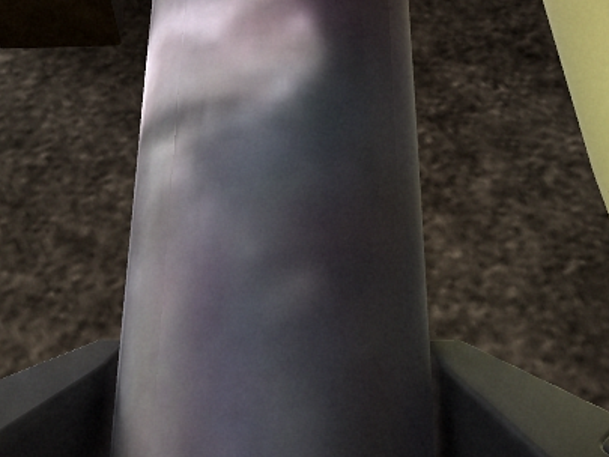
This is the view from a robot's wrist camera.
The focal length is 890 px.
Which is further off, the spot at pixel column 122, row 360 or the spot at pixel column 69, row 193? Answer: The spot at pixel column 69, row 193.
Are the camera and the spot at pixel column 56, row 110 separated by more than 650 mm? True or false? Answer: True.
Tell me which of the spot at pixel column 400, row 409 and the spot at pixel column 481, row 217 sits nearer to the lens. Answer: The spot at pixel column 400, row 409.
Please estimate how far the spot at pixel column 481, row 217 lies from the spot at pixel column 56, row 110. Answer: 407 mm.
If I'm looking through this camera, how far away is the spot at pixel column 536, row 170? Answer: 794 mm.
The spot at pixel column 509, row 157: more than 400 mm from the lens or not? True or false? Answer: True.
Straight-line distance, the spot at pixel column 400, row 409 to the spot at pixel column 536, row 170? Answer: 737 mm.
